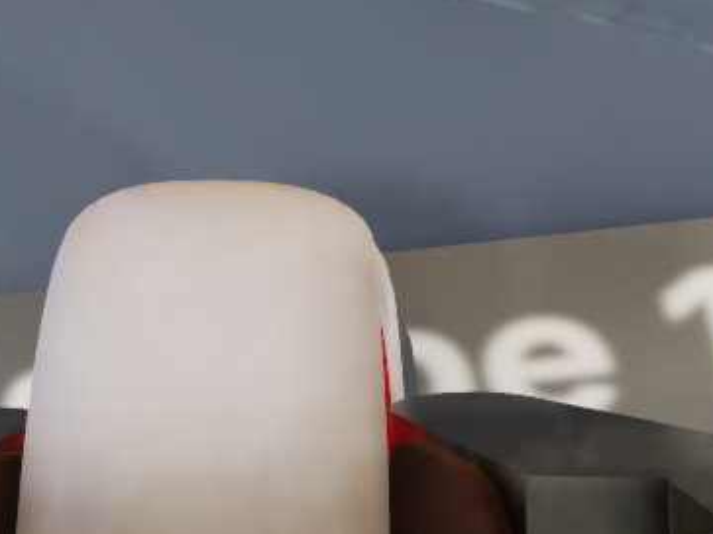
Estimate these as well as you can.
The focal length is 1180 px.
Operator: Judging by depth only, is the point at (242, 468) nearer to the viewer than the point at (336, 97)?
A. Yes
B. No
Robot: A
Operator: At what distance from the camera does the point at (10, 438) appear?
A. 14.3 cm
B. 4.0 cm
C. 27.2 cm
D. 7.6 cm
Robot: A
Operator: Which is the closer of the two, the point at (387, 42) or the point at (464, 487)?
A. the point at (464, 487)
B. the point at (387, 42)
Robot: A
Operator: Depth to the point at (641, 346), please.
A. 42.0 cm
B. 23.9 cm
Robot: B
